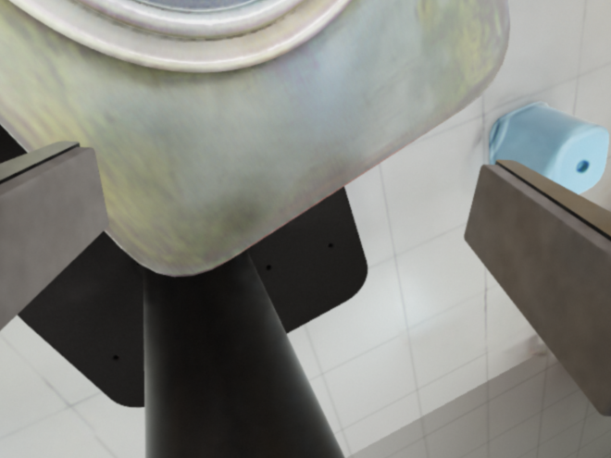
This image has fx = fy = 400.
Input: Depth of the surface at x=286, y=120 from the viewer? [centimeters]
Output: 15.2 cm
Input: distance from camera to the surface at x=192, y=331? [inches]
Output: 15.1 in
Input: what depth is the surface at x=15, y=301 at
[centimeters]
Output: 6.0 cm
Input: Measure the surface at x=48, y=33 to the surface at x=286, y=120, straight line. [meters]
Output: 0.077 m
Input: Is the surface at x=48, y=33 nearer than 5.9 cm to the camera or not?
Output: no
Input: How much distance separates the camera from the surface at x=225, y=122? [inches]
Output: 5.7 in
